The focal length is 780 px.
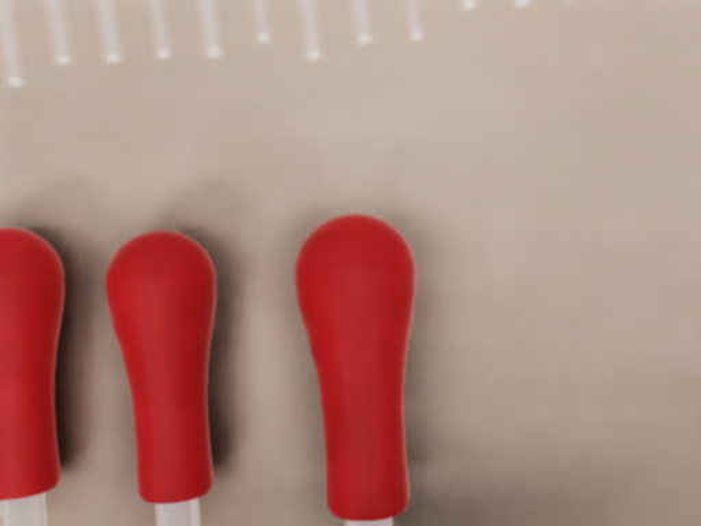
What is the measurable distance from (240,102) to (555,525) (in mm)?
80

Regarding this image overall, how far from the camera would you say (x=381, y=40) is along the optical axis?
0.12 meters

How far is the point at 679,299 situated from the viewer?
0.387ft

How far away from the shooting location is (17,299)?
0.345 ft

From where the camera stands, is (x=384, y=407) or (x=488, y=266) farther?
(x=488, y=266)

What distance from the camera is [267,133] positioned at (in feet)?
0.39

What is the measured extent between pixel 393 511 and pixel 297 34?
71 mm

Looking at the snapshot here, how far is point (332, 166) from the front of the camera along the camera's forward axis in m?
0.12

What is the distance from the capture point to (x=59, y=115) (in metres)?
0.12

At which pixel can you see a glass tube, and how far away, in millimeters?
[260, 15], 114 millimeters

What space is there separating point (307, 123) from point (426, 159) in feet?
0.06

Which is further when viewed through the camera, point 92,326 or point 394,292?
point 92,326

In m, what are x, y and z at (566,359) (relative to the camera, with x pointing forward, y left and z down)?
(0.118, -0.033, 0.015)

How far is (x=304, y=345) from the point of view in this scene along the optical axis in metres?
0.12

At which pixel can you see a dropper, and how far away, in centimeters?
(366, 421), 9.4 centimeters

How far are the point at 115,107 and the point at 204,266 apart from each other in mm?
31

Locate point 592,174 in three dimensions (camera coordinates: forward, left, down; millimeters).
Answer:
(119, -37, -13)

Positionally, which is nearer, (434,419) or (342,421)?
(342,421)

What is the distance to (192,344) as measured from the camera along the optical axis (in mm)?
107
